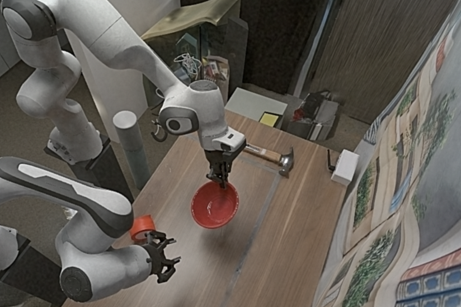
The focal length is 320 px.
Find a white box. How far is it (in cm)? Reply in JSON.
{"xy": [344, 161], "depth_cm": 128.5}
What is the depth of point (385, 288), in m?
0.54
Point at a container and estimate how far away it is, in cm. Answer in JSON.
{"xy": [318, 121], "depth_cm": 238.3}
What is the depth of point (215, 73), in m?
2.22
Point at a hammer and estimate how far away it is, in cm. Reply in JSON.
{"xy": [283, 160], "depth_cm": 129.7}
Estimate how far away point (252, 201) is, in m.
1.24
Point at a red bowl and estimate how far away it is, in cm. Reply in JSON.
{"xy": [221, 207], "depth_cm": 104.9}
